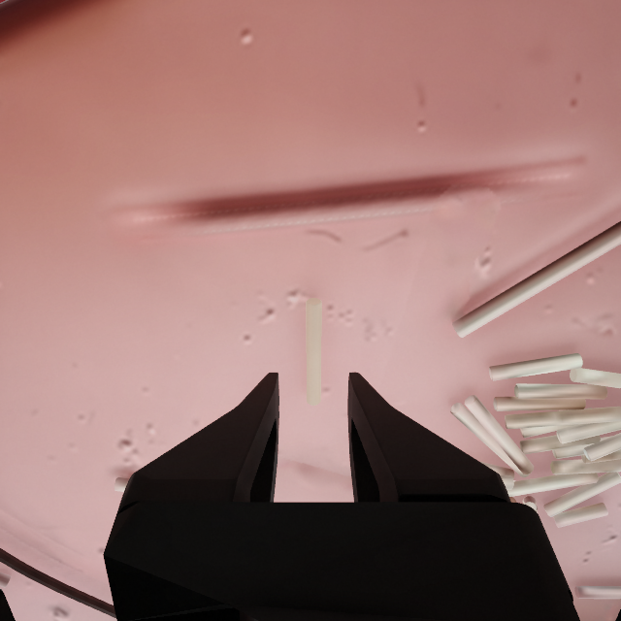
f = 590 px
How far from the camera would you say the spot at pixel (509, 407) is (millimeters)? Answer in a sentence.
Measured from the camera, the spot at pixel (509, 407) is 202 mm away.
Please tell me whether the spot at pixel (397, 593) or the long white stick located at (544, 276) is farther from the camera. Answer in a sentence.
Comparing the spot at pixel (397, 593) with the long white stick located at (544, 276), the object at greater depth is the long white stick located at (544, 276).
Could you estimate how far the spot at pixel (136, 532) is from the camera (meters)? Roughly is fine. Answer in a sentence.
The z-distance from the camera to the spot at pixel (136, 532) is 0.09 m.
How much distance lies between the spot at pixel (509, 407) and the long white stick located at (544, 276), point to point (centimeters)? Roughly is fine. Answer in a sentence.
The real-world distance between the spot at pixel (509, 407) and the long white stick located at (544, 276) is approximately 5 cm.
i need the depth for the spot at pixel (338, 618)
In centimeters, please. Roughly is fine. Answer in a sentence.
The spot at pixel (338, 618) appears at a camera distance of 8 cm.
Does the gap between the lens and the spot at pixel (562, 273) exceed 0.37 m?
no
